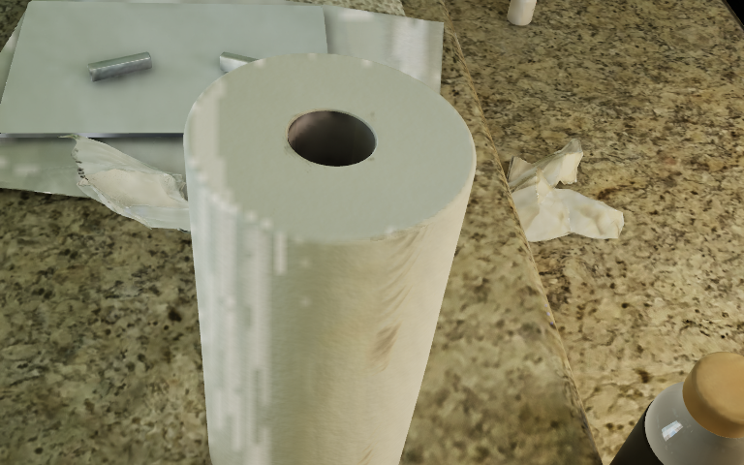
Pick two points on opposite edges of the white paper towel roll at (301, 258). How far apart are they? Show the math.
Real span ≈ 12.3 cm
Edge pixels: (193, 258), (453, 258)
Apparent span = 453 - 193 = 260 px
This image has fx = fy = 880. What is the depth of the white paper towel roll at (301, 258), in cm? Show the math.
Distance from the camera = focal length * real span / apparent span = 880 * 12.3 / 260 = 41.6 cm
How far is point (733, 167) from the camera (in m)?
1.02
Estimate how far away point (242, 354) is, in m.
0.44
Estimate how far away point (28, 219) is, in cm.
71.9
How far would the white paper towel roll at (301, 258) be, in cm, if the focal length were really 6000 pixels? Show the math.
Distance from the camera = focal length * real span / apparent span = 6000 * 12.3 / 260 = 283.8 cm
